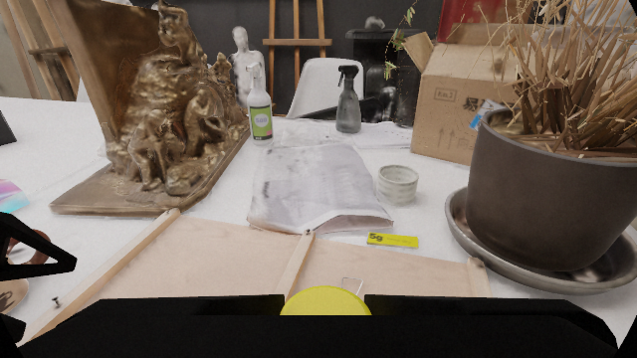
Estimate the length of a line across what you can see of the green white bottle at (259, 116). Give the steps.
Real size ≈ 18.7 cm
Edge pixels: (257, 78), (262, 146)
Size in the image = √((262 − 257)² + (146 − 78)²) = 68 px
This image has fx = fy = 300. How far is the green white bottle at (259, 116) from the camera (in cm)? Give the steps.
Distance from the camera = focal length × real size ÷ size in the image = 300 × 18.7 ÷ 68 = 82.5 cm
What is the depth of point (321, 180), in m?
0.67
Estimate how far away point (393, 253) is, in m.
0.51
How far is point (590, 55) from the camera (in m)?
0.38
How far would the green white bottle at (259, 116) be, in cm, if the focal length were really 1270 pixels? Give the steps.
Distance from the camera = focal length × real size ÷ size in the image = 1270 × 18.7 ÷ 68 = 349.2 cm
